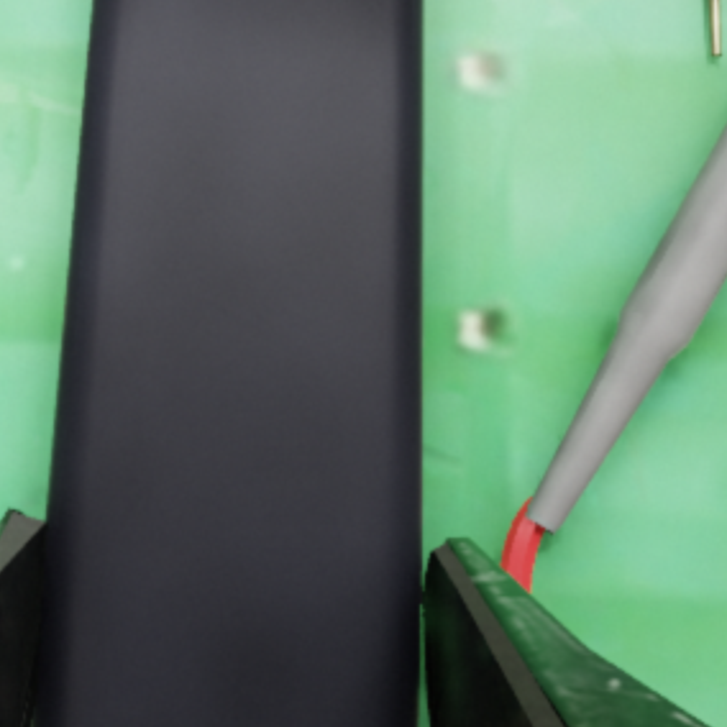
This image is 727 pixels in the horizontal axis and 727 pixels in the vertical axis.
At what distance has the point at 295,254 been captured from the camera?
0.153 metres

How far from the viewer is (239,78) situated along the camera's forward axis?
157 millimetres

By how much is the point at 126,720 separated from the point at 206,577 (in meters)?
0.019

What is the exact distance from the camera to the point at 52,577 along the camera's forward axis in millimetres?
143

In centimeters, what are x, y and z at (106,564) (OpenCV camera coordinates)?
(-3.1, 2.4, 14.2)

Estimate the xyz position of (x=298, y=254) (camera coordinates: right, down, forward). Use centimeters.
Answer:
(-0.8, -1.4, 15.3)

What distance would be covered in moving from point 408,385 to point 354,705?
39 millimetres

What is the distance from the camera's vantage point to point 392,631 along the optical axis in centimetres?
14.5

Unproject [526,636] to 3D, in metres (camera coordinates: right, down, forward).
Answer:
(0.014, 0.025, 0.113)

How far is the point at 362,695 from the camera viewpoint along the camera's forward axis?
0.471 feet

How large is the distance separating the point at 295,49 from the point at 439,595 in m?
0.072

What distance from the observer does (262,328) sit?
0.493ft

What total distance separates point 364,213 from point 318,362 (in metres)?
0.020

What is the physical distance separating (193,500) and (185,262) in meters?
0.030

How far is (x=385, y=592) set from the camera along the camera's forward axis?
0.478 ft

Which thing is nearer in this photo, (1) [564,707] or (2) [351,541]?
(1) [564,707]

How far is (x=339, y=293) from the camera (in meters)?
0.152

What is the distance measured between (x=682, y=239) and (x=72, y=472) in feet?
0.283

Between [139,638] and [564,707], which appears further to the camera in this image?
[139,638]

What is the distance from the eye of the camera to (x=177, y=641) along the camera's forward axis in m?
0.142
